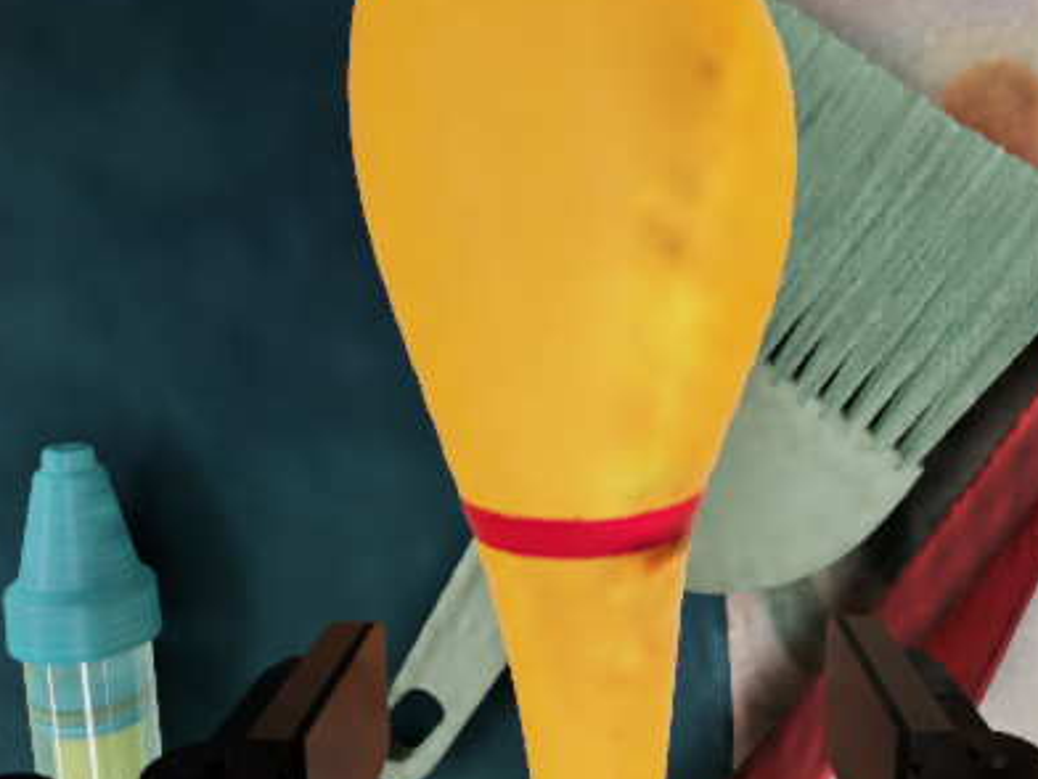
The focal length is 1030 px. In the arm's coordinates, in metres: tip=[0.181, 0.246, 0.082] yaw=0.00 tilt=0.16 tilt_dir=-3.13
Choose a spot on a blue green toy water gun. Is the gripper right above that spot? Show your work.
Blue green toy water gun: at (86, 605)
Going straight down, the gripper lands at: (629, 624)
Gap right in the image ≈ -0.123 m
Gap up in the image ≈ -0.015 m
Image right, in the arm's axes = (cos(yaw), sin(yaw)) = (cos(0.00), sin(0.00)) = (1.000, 0.000)
Image up, in the arm's axes = (-sin(yaw), cos(yaw)) = (0.000, 1.000)
Move = gap right × image right + gap up × image up = -0.123 × (1.000, 0.000) + (-0.015) × (0.000, 1.000) = (-0.123, -0.015) m
New position = tip + move = (0.181, 0.246) + (-0.123, -0.015) = (0.058, 0.231) m
Distance to move = √((-0.123)² + (-0.015)²) = 0.124 m
Lined up (within 0.02 m)? 0.124 ≥ 0.02, so no
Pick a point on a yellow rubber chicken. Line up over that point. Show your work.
Yellow rubber chicken: at (605, 356)
Going straight down, the gripper lands at: (629, 624)
Gap right in the image ≈ -0.002 m
Gap up in the image ≈ 0.047 m
Image right, in the arm's axes = (cos(yaw), sin(yaw)) = (cos(0.00), sin(0.00)) = (1.000, 0.000)
Image up, in the arm's axes = (-sin(yaw), cos(yaw)) = (0.000, 1.000)
Move = gap right × image right + gap up × image up = -0.002 × (1.000, 0.000) + 0.047 × (0.000, 1.000) = (-0.002, 0.047) m
New position = tip + move = (0.181, 0.246) + (-0.002, 0.047) = (0.179, 0.293) m
Distance to move = √((-0.002)² + 0.047²) = 0.047 m
Lined up already (within 0.02 m)? 0.047 ≥ 0.02, so no
